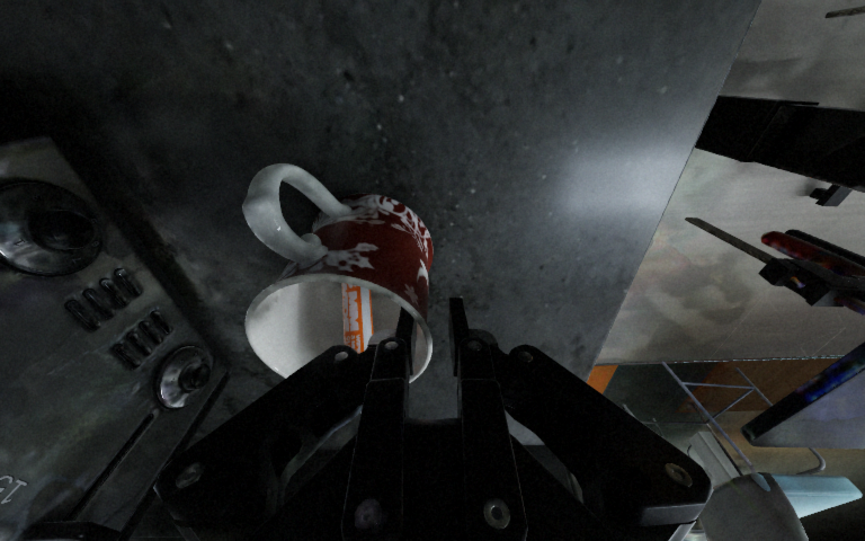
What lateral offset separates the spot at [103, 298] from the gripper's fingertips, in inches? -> Approximately 8.3 inches to the left.
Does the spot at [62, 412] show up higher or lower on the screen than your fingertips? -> In the picture, the spot at [62, 412] appears lower than the fingertips.
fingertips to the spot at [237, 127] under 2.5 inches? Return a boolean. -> False
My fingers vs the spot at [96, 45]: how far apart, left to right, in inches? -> 6.8 inches to the left.
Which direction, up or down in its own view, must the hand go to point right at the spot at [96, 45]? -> Looks like up.
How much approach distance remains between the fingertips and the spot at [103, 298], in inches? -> 0.9 inches in the pointing direction.
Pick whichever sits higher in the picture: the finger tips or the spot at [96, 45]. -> The spot at [96, 45] is higher in the picture.
